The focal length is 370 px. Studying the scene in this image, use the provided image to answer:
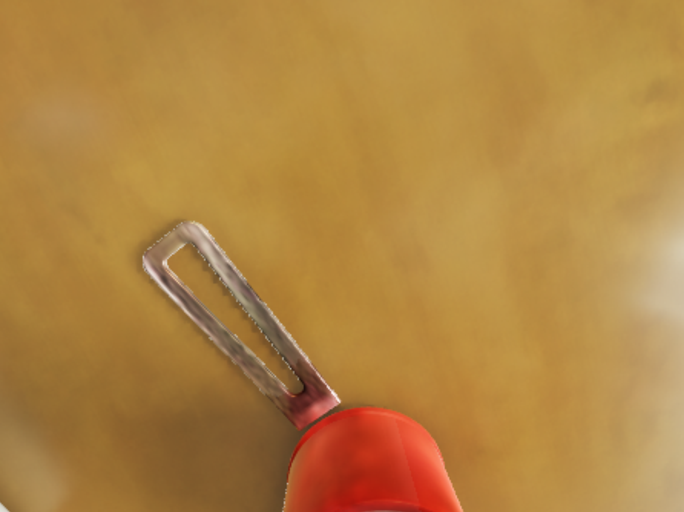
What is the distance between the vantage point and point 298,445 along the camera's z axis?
11.2cm

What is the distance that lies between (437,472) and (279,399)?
48 millimetres

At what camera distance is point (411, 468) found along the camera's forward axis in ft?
0.293

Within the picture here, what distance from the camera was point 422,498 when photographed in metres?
0.080

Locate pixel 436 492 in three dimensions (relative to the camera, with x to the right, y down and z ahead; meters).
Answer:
(0.022, 0.056, 0.085)

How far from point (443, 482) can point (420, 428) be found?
2.0 centimetres

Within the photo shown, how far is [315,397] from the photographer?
110mm

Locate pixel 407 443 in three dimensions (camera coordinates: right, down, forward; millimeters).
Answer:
(18, 51, 99)

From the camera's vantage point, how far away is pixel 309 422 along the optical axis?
4.38 inches

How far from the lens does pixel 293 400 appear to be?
4.33 inches

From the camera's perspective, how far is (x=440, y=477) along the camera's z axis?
0.307ft

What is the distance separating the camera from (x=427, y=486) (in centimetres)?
8.5
